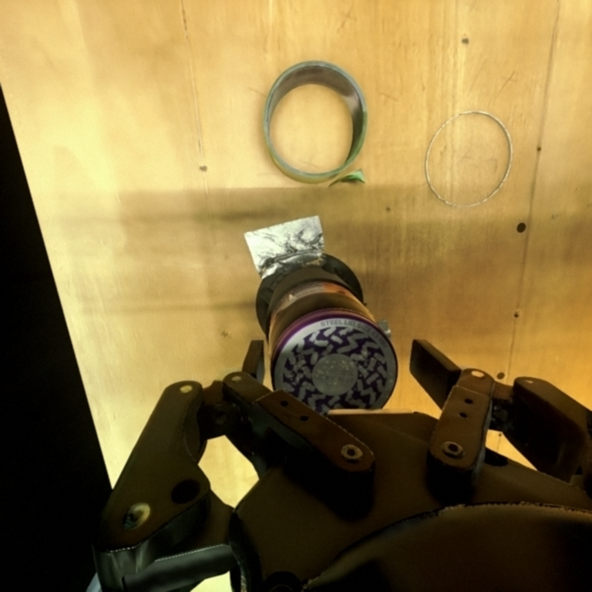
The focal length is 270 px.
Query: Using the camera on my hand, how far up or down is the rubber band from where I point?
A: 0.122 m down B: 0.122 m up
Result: B: 0.122 m up
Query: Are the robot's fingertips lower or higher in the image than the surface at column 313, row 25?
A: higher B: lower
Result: B: lower
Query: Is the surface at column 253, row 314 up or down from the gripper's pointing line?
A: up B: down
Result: B: down
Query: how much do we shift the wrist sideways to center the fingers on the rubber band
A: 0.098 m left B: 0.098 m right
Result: B: 0.098 m right
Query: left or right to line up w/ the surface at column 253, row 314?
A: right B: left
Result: B: left
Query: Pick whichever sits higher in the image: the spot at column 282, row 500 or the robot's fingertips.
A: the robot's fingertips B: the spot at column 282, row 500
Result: A: the robot's fingertips
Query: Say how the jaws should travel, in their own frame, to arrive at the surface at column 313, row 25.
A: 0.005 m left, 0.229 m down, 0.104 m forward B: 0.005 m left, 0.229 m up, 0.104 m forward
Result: B: 0.005 m left, 0.229 m up, 0.104 m forward
